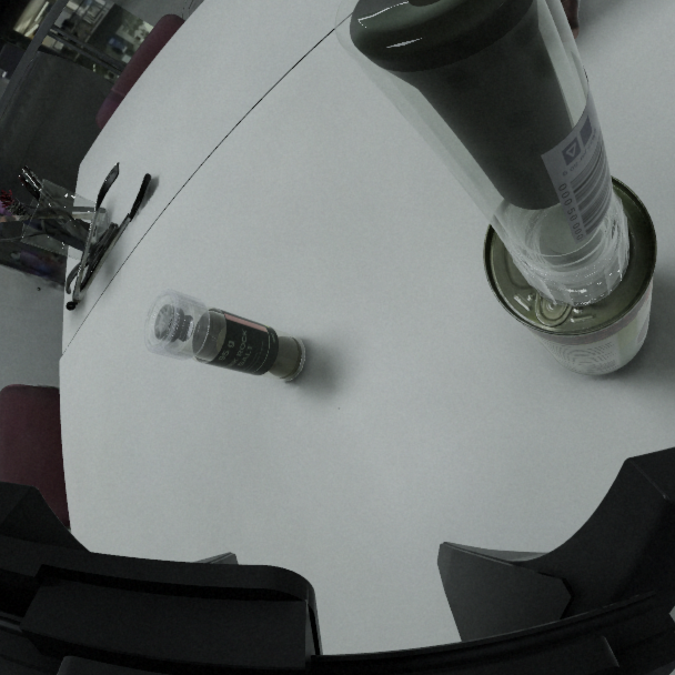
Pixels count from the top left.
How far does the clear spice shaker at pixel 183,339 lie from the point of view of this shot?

11.3 inches

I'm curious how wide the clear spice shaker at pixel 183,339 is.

1.6 inches

